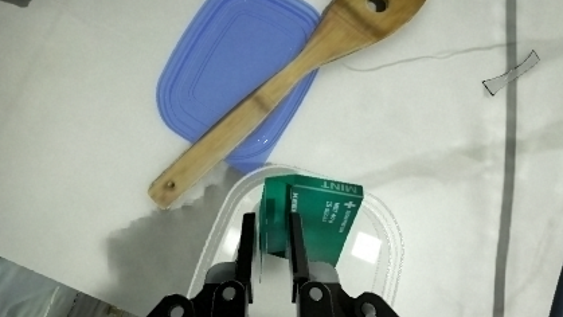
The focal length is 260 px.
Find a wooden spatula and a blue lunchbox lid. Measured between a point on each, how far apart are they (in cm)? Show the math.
Wooden spatula: pixel (339, 31), depth ≈ 21.9 cm
Blue lunchbox lid: pixel (207, 82), depth ≈ 22.4 cm
Difference in the image plane ≈ 12.2 cm
Depth difference = 22.4 - 21.9 = 0.5 cm
Straight-line distance = √(difference in the image plane² + depth difference²) = √(12.2² + 0.5²) = 12.2 cm
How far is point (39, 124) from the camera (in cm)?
23.1
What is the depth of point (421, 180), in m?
0.223
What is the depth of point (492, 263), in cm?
21.6
